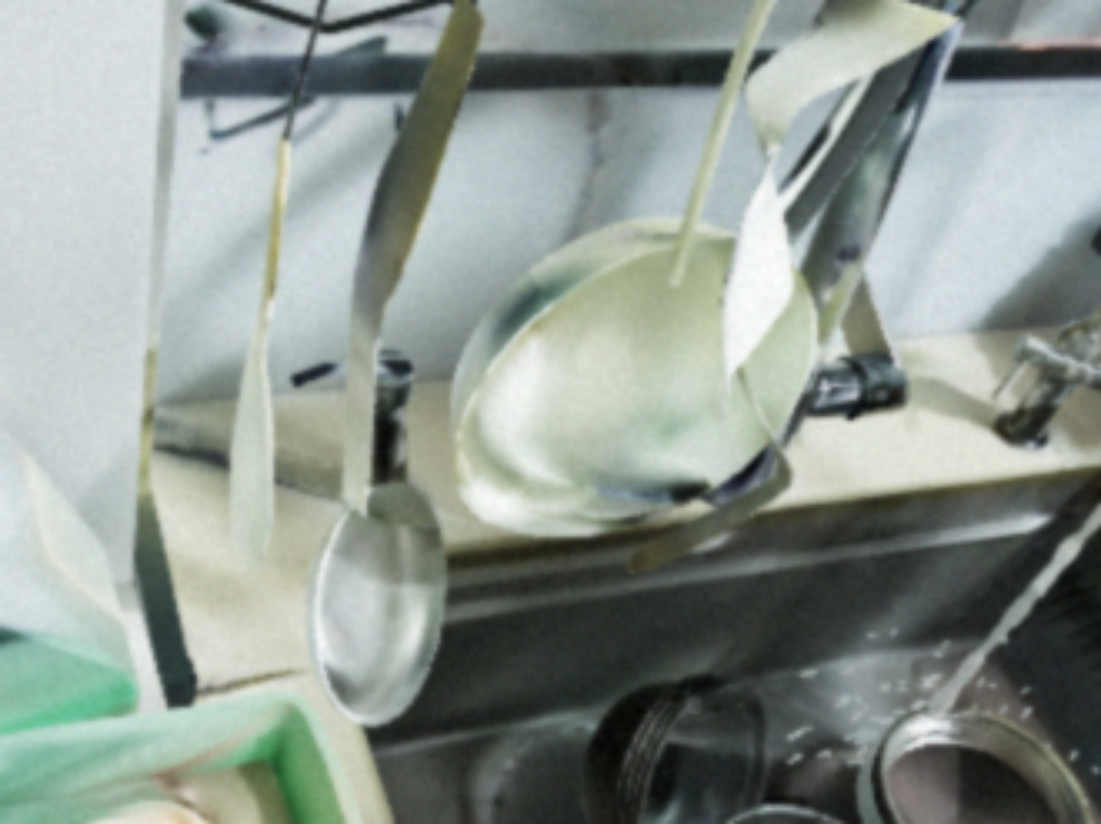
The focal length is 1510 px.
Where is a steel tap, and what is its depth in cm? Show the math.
Location: (1065, 365)
Edge pixels: (998, 432), (1100, 349)
Size in the image = sqrt((1100 - 998)^2 + (432 - 349)^2) = 132 px
Physical size: about 9.5 cm
Distance from the camera = focal length * physical size / size in the image = 1510 * 9.5 / 132 = 108.7 cm
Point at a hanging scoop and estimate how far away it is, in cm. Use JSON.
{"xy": [608, 335], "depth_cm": 64.5}
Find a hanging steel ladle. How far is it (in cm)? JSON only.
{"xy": [345, 612], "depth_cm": 67.5}
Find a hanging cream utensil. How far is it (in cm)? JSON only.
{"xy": [248, 525], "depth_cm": 59.9}
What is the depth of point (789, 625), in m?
1.126
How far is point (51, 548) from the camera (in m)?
0.552
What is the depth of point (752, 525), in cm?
102.2
